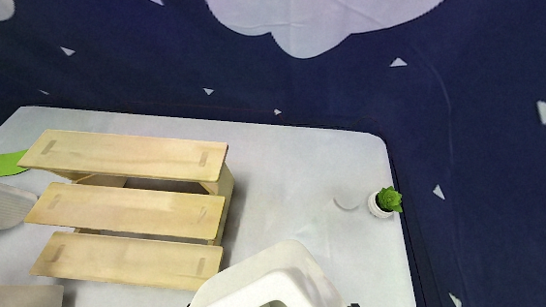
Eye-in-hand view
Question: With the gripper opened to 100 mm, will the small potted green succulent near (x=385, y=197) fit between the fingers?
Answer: Yes.

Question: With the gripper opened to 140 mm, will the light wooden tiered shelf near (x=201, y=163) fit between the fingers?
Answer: No.

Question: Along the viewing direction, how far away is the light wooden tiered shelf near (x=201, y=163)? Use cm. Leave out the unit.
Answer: 30.8

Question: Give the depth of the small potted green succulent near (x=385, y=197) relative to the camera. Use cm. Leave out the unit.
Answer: 39.1

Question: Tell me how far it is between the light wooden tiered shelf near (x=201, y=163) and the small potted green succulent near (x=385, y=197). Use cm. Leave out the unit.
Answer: 33.9

